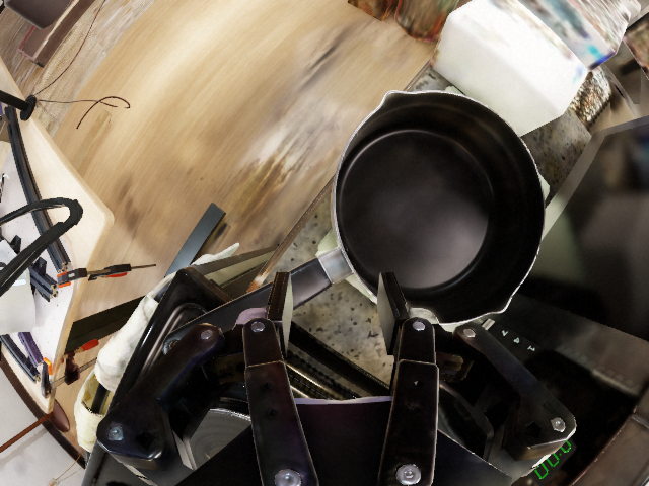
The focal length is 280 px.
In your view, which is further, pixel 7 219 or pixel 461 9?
pixel 461 9

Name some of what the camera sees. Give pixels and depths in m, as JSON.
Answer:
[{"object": "black pot", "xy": [454, 218], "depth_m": 0.301}]

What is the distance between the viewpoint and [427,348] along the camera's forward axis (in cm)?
8.4

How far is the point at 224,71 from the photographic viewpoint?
1135mm

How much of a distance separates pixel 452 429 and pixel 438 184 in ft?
0.818

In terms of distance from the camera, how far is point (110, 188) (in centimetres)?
115.3

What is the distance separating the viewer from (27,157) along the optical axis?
370 millimetres

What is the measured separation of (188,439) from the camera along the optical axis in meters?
0.073

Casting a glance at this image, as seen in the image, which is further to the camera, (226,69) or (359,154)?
(226,69)

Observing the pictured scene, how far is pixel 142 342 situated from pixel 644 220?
0.515 m

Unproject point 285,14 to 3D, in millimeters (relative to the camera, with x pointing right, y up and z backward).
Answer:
(-202, 1183, -1122)

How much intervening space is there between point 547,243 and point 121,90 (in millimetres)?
1848

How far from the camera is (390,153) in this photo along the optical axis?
299 mm

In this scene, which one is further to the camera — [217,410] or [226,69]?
[226,69]

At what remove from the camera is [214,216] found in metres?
1.095

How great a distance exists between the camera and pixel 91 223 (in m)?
0.393

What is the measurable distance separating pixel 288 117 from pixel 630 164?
1185 mm

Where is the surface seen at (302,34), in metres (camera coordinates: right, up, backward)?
(-0.107, 1.024, -1.129)
